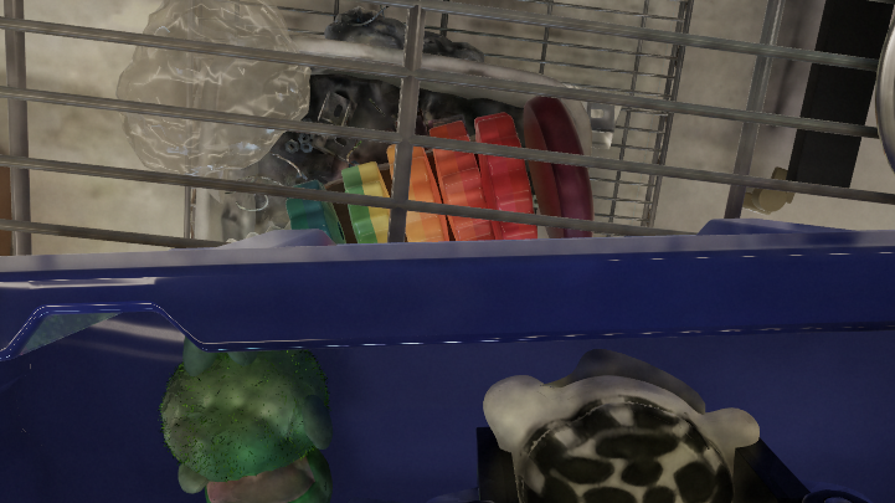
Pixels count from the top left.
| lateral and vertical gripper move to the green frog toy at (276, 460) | Left by 9 centimetres / down by 2 centimetres. |
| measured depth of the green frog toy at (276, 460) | 20 centimetres. |
